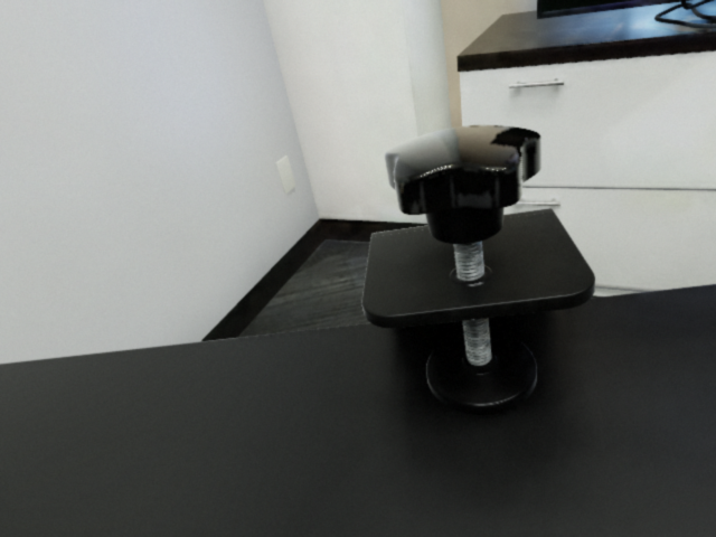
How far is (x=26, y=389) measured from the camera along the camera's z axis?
24.0 cm

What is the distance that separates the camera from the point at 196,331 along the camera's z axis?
1.445m

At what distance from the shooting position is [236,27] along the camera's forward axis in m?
1.493

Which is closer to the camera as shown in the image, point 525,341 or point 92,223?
point 525,341

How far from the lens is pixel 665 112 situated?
1108 mm

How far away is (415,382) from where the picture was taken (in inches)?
7.57

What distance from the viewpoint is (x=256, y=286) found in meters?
1.675

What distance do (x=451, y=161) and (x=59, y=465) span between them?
0.187 metres

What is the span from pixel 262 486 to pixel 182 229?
1.297m

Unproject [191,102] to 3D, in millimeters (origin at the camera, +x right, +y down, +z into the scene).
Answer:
(-457, -458, 1360)

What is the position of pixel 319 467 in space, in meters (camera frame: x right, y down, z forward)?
(-0.013, 0.068, 0.168)

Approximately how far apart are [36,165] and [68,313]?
32.2cm

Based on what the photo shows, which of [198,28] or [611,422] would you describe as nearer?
[611,422]

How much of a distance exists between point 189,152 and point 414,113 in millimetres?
715

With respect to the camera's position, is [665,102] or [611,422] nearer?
[611,422]

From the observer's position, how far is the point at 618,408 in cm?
16.3

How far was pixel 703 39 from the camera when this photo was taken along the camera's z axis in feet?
3.296
